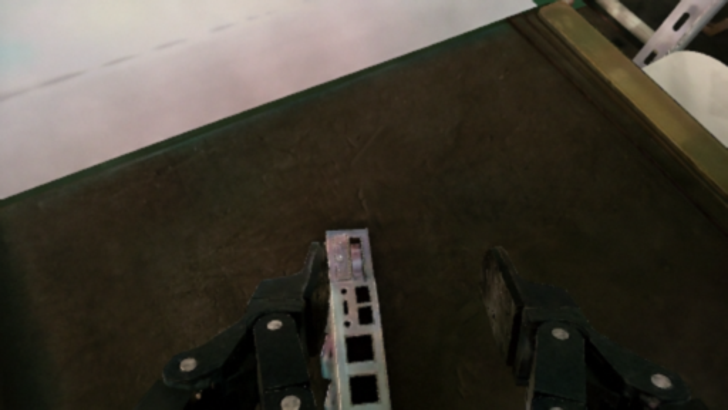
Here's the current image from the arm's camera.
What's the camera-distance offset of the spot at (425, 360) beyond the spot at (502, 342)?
14.0 centimeters.
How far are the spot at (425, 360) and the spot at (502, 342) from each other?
14.9 centimeters.
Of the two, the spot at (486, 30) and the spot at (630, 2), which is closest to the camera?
The spot at (486, 30).
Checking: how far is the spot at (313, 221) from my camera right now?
30.8 centimeters.
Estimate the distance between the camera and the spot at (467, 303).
29.4 centimeters.
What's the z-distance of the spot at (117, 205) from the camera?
29.7 centimeters.
